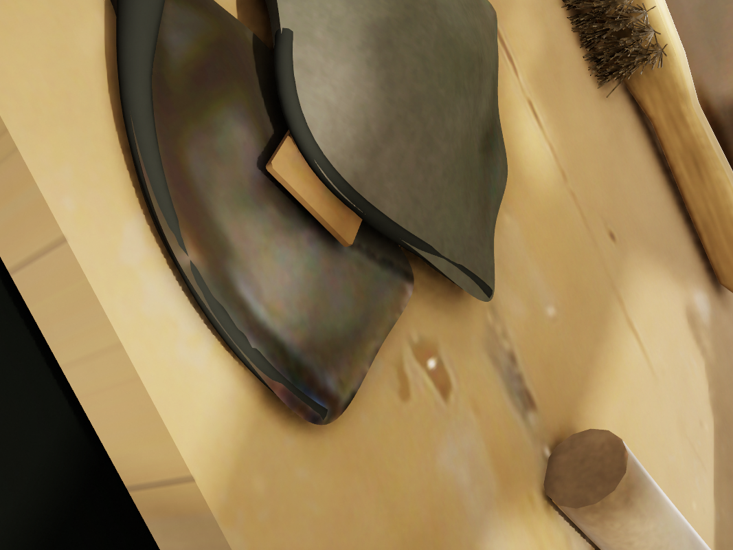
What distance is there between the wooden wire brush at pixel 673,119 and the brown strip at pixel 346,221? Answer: Approx. 22.9 centimeters.
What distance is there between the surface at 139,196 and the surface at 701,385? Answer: Approx. 25.6 centimeters.
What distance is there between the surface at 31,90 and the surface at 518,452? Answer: Approx. 14.9 centimeters.
